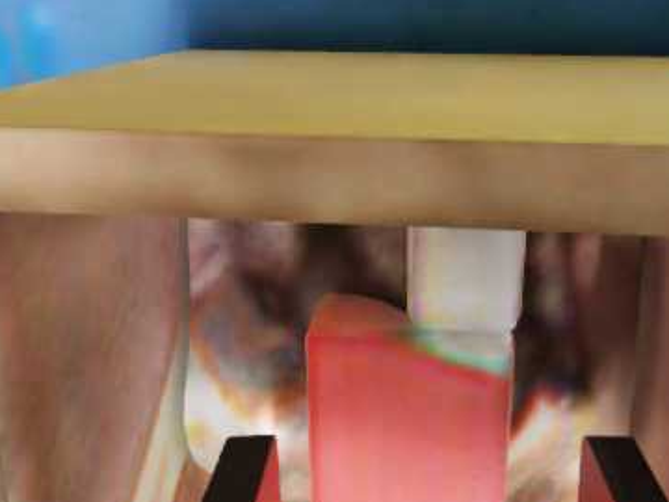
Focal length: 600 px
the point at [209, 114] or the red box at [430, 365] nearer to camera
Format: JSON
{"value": "point at [209, 114]"}
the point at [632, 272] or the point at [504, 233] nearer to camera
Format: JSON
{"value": "point at [504, 233]"}
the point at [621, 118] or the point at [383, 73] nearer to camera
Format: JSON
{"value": "point at [621, 118]"}
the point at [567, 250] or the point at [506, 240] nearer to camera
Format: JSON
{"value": "point at [506, 240]"}
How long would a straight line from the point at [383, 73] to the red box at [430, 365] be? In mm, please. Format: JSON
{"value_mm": 48}
